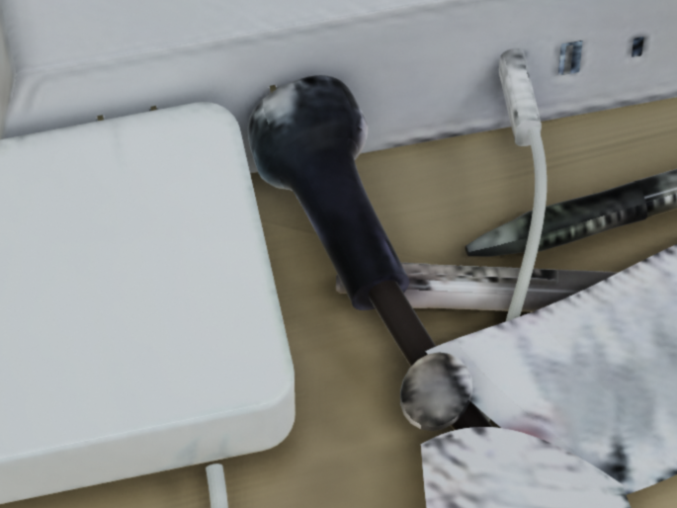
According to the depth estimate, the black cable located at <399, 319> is 82.2 centimetres from the camera.
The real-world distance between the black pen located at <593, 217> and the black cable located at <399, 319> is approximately 6.4 centimetres.
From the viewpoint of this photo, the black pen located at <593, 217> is 85.9 centimetres away.
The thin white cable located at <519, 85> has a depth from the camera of 85.2 centimetres.
